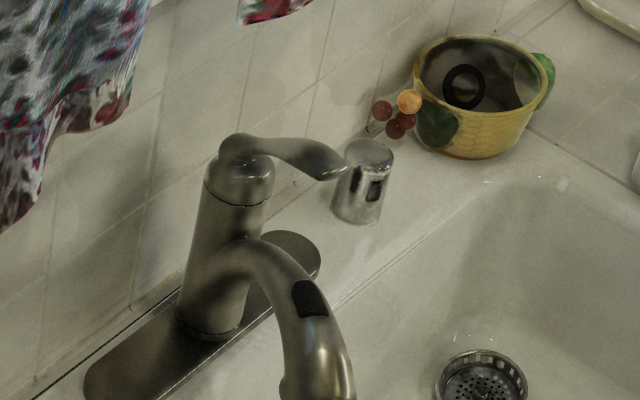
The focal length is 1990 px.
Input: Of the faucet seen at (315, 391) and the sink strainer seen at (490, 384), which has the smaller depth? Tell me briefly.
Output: Should be the faucet.
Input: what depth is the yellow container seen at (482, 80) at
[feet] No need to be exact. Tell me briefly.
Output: 6ft.
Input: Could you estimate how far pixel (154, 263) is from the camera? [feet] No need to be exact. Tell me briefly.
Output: 5ft, roughly.
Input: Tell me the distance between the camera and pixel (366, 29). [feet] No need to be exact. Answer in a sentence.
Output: It's 6ft away.
